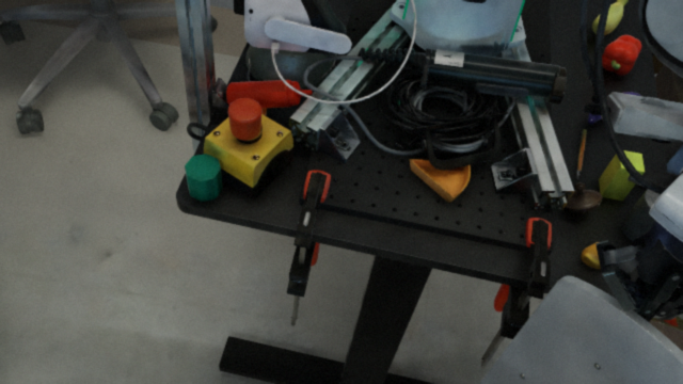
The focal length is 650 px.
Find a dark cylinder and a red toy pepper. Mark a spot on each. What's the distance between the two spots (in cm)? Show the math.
Dark cylinder: at (458, 67), depth ≈ 82.7 cm
Red toy pepper: at (616, 51), depth ≈ 94.1 cm
Difference in the image plane ≈ 25.2 cm
Depth difference = 94.1 - 82.7 = 11.4 cm
Straight-line distance = √(difference in the image plane² + depth difference²) = √(25.2² + 11.4²) = 27.7 cm
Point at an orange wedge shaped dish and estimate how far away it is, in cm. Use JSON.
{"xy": [449, 178], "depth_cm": 80.0}
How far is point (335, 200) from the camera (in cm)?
77.1
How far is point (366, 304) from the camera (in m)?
1.04
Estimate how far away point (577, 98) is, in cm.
93.3
